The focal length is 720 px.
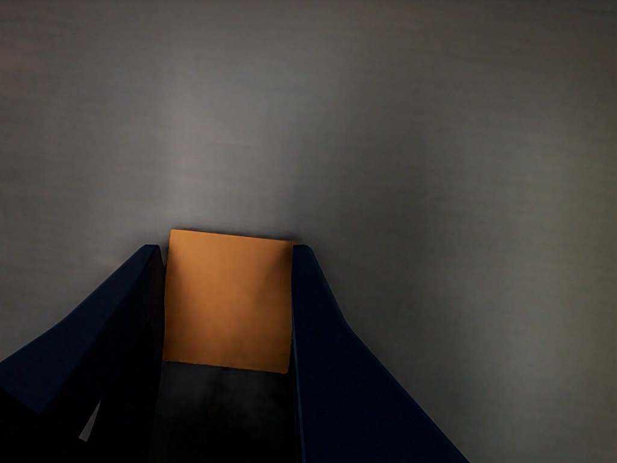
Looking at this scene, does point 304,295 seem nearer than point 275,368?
Yes

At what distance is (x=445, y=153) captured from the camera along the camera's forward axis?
5.62 inches

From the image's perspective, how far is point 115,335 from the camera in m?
0.107

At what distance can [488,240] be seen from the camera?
14.3 cm

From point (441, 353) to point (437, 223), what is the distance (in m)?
0.026

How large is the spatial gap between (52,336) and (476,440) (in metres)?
0.086

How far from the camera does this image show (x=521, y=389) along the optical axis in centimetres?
14.3

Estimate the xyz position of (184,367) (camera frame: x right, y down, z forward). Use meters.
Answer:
(-0.025, 0.027, 0.144)

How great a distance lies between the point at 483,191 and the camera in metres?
0.143

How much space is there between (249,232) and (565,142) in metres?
0.066

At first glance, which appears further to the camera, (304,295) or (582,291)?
(582,291)

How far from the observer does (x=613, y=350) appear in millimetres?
142

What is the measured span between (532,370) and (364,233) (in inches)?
1.69

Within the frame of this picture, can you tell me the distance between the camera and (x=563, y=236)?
14.2 centimetres

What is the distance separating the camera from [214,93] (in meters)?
0.144

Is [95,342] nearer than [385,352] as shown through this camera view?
Yes

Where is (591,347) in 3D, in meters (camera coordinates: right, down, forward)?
(0.056, 0.023, 0.142)

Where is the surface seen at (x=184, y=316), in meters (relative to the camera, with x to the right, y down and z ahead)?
(-0.024, 0.017, 0.140)

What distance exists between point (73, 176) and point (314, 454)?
91 millimetres

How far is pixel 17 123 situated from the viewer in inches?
5.68

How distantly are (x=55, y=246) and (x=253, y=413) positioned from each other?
5.2 cm
